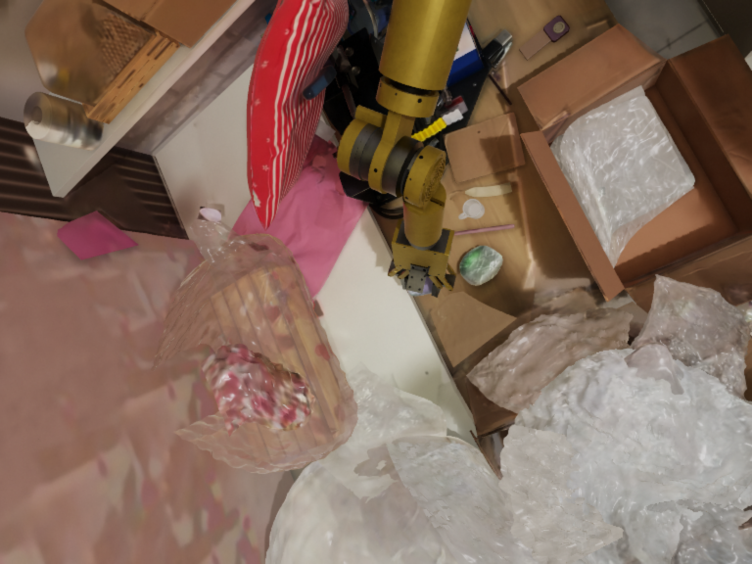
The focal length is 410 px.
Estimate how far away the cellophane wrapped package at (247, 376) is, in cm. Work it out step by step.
Actual span ~ 45.8 cm
Endpoints: (199, 264), (288, 469)
Span in the image = sqrt((288 - 199)**2 + (469 - 264)**2) = 223 px
Distance from the camera = focal length * actual span / span in the image = 410 * 45.8 / 223 = 84.2 cm
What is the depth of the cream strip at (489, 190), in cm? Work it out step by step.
Actual span ~ 8.4 cm
Endpoints: (466, 194), (511, 187)
Span in the image = sqrt((511 - 466)**2 + (194 - 187)**2) = 46 px
Distance from the camera = focal length * actual span / span in the image = 410 * 8.4 / 46 = 74.9 cm
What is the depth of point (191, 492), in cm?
75.9
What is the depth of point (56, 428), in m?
0.64
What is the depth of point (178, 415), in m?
0.81
